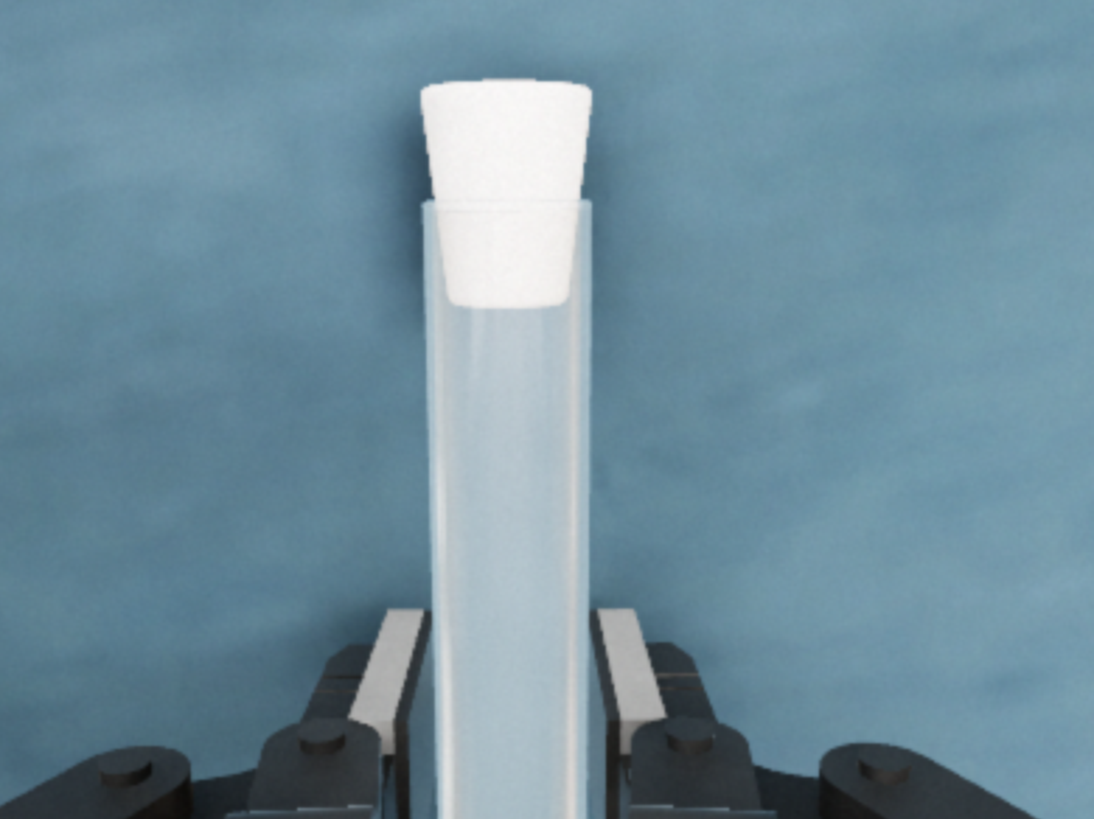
the white stopper at 467,133 grasp width	13 millimeters
the white stopper at 467,133 longest dimension	19 millimeters
the white stopper at 467,133–the clear test tube at 528,318 distance	22 millimeters
